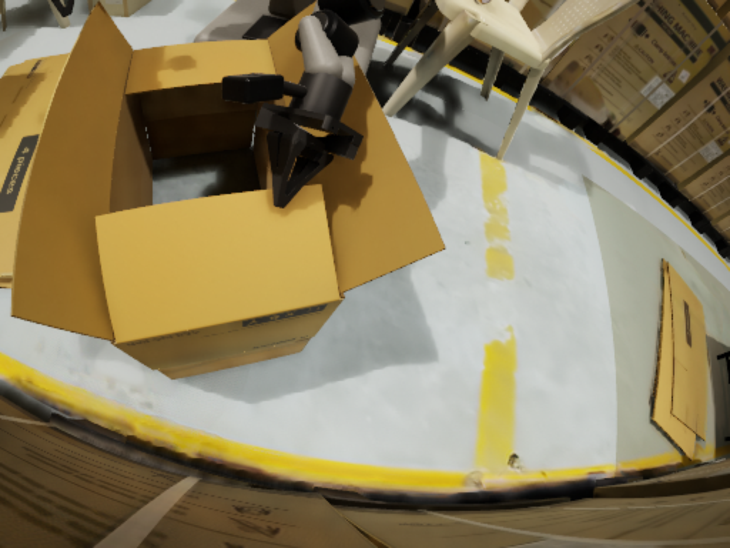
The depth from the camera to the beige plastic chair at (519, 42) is 73.8 centimeters.
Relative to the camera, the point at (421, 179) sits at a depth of 99.1 centimeters.
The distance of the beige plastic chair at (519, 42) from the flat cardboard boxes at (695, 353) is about 161.2 centimeters.
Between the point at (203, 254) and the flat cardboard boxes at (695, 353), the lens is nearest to the point at (203, 254).
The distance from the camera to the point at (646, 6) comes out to 82.2 centimeters.
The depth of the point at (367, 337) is 75.0 centimeters.
